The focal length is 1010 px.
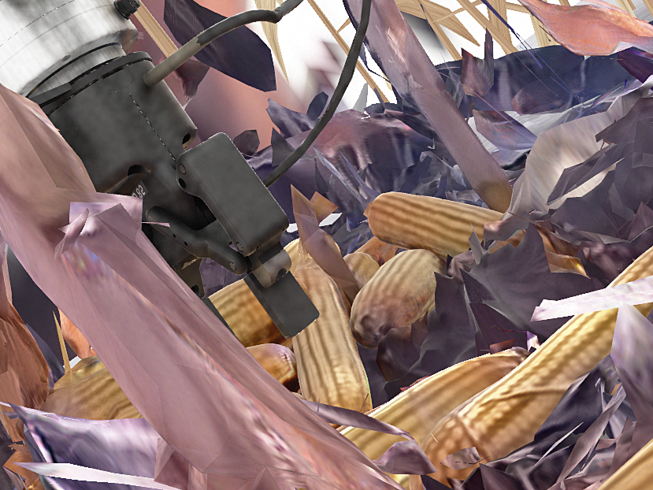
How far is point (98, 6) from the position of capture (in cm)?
51.4

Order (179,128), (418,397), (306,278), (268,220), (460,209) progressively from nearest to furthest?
(268,220)
(179,128)
(418,397)
(306,278)
(460,209)

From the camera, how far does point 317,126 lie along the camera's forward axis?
562mm

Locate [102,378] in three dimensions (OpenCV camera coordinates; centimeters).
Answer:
(-17.4, 10.4, 78.9)

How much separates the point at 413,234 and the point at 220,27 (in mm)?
485

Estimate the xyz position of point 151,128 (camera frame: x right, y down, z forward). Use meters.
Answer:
(-0.088, -0.058, 0.511)

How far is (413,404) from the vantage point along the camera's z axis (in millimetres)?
563

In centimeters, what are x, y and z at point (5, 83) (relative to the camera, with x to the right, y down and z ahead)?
(-15.9, -8.0, 50.3)

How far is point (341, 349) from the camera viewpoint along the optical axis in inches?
28.64

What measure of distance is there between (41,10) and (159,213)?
0.114m

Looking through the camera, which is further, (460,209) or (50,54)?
(460,209)

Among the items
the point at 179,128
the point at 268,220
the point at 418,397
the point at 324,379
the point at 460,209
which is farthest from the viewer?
the point at 460,209

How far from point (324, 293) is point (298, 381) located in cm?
8.6

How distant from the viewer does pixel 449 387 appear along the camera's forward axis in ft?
1.888

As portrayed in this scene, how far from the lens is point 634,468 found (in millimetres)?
312

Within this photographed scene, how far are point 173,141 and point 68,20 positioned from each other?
0.254 feet

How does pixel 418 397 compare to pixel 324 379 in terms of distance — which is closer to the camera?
pixel 418 397

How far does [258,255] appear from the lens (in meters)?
0.490

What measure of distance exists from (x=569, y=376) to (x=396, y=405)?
11.4 centimetres

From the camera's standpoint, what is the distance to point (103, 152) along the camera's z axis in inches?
19.90

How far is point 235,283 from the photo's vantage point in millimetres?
791

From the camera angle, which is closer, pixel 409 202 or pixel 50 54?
pixel 50 54

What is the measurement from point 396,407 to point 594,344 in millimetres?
123
